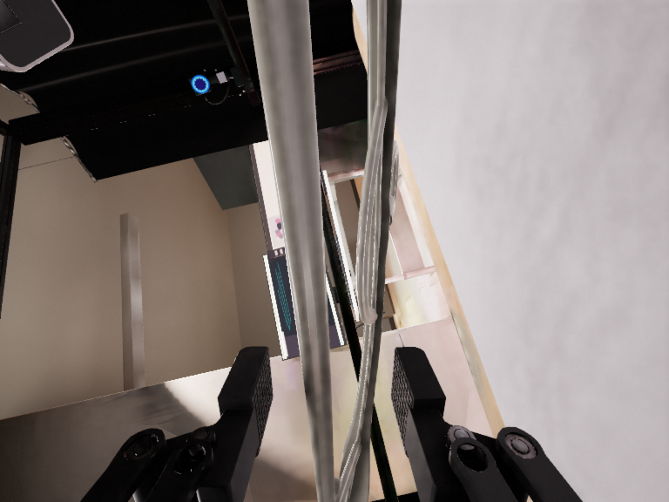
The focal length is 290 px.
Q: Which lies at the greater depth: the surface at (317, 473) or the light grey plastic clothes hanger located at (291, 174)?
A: The surface at (317, 473)
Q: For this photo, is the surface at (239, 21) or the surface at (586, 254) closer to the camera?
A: The surface at (586, 254)
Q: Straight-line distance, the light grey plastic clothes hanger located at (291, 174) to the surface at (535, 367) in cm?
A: 24.9 cm
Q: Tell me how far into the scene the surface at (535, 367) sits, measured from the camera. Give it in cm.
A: 21.2 cm
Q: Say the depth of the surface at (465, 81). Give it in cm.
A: 21.2 cm
